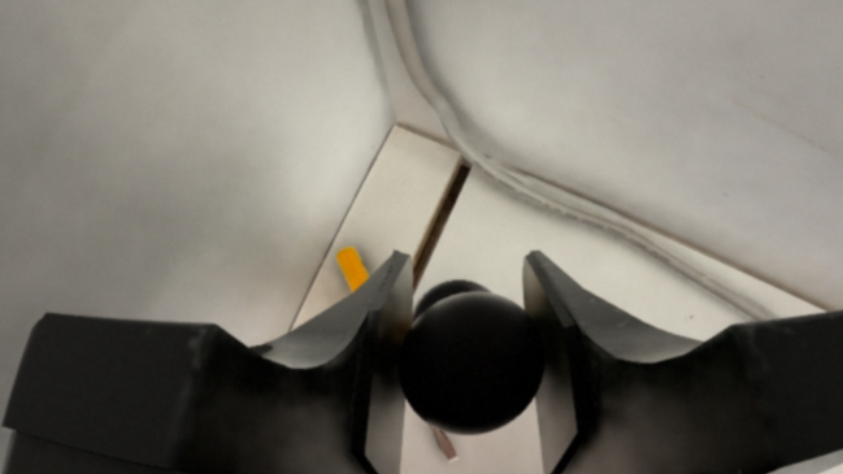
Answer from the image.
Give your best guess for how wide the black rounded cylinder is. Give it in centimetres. 3.0 centimeters.
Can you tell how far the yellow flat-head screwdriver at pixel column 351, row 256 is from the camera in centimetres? 28.5 centimeters.
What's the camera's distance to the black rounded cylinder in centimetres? 9.6 centimeters.
